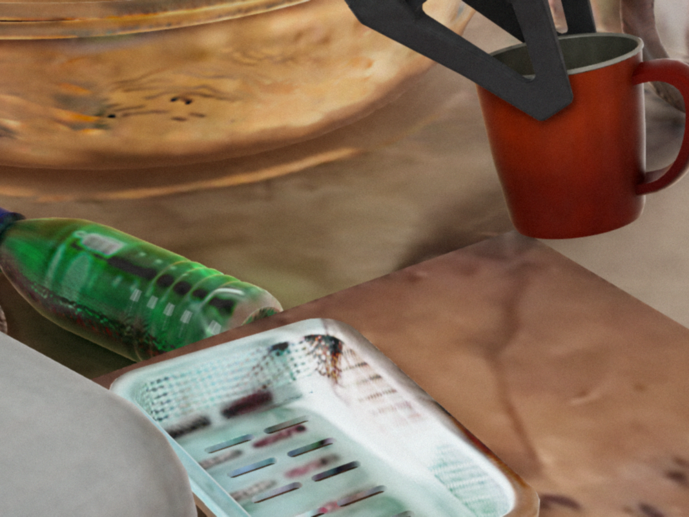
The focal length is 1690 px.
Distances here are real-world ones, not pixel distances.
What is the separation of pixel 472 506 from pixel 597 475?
5.9cm

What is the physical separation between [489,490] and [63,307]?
0.959 feet

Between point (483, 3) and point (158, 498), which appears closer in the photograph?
point (158, 498)

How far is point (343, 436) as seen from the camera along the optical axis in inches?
23.76

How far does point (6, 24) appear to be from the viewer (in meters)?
0.836

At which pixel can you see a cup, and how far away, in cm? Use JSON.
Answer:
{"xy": [604, 123], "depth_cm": 60.8}

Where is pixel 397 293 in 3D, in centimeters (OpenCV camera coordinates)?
(2.2, 1.5, 70.1)

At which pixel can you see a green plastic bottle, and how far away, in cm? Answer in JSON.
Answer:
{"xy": [40, 259], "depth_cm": 78.5}

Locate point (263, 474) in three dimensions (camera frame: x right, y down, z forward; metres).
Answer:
(-0.028, 0.074, 0.582)

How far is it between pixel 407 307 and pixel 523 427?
0.092m

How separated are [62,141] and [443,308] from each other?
289 mm

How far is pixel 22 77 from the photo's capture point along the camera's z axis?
2.822 feet

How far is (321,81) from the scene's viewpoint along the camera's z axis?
923 mm

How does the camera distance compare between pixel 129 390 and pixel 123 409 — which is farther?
pixel 129 390

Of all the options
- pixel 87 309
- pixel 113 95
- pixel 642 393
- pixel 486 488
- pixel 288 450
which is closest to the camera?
pixel 486 488

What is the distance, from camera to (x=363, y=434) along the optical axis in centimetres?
60.5

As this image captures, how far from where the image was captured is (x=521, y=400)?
634mm

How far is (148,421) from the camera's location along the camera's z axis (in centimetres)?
40.1

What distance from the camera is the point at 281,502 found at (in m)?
0.569
